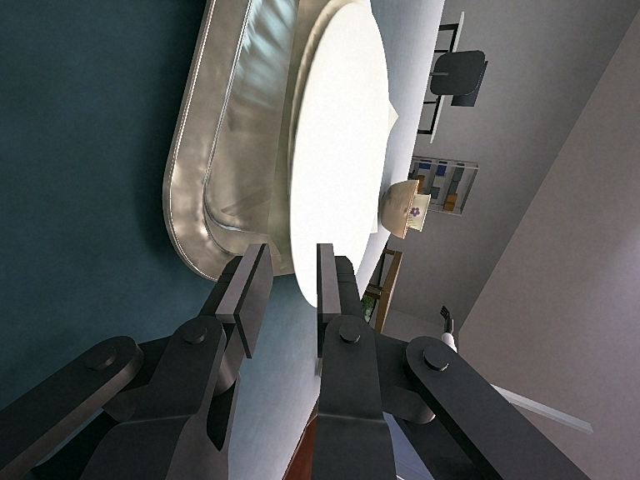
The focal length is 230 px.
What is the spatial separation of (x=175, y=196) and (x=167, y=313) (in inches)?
1.97

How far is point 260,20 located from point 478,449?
0.478ft

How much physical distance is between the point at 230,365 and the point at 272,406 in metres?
0.19

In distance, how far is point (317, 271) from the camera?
78 mm

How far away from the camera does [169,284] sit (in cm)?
8.8

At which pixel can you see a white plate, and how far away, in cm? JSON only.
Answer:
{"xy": [356, 74], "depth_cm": 16.6}

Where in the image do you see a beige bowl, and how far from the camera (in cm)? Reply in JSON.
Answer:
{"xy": [398, 217], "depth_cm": 42.8}

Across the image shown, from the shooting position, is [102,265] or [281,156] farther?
[281,156]

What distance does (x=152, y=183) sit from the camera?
0.07m

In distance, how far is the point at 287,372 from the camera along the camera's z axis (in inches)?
8.90

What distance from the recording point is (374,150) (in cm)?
24.7

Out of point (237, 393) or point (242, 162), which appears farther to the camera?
point (242, 162)

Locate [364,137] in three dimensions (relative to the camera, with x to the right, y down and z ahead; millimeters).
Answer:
(43, -98, 224)

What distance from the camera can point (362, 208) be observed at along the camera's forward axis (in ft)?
0.85

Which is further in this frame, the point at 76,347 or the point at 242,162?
the point at 242,162

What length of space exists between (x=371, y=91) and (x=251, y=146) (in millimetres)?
143

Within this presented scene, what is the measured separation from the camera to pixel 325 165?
0.510ft

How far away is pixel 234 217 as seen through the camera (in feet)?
0.36

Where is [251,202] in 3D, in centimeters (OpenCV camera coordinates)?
(-3.4, -1.9, 11.7)
